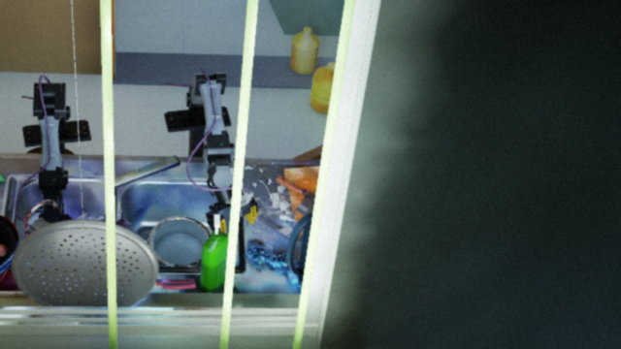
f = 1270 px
The real-world distance between the yellow bottle at (x=304, y=50) and the blue scrubber at (x=258, y=255) is approximately 1.87 meters.
The real-world distance between the spot at pixel (x=358, y=205) and the spot at pixel (x=179, y=281) is approximately 0.75 meters.
The real-world distance between the spot at pixel (x=527, y=61) and the spot at pixel (x=316, y=110) is approximately 2.74 meters.
The real-world distance between the spot at pixel (x=538, y=44) and the spot at pixel (x=263, y=257) is approximately 1.36 meters.
In camera coordinates, the yellow bottle at (x=304, y=50) has a depth of 5.50 meters.
The estimated depth of the blue scrubber at (x=258, y=255) from the camera is 3.80 meters.
